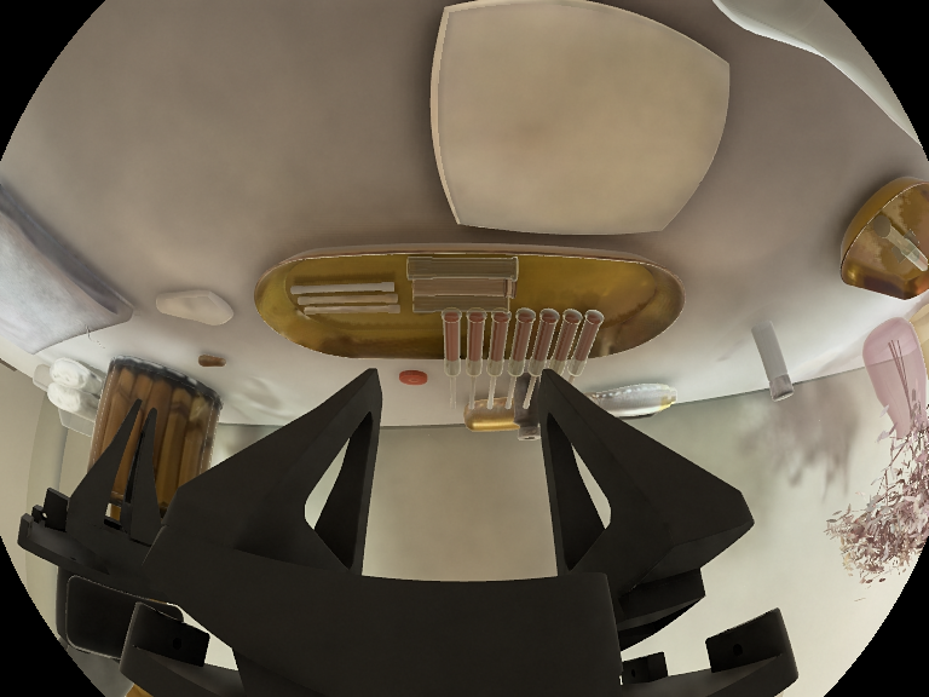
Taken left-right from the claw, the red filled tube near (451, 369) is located 5 millimetres left.
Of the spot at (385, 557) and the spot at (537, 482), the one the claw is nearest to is the spot at (537, 482).
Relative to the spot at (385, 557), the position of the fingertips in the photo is higher.
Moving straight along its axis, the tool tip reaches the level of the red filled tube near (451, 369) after 59 millimetres.
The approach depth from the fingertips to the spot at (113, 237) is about 29 millimetres.
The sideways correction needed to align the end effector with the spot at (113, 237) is 174 millimetres left.
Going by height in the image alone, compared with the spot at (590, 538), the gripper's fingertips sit higher.
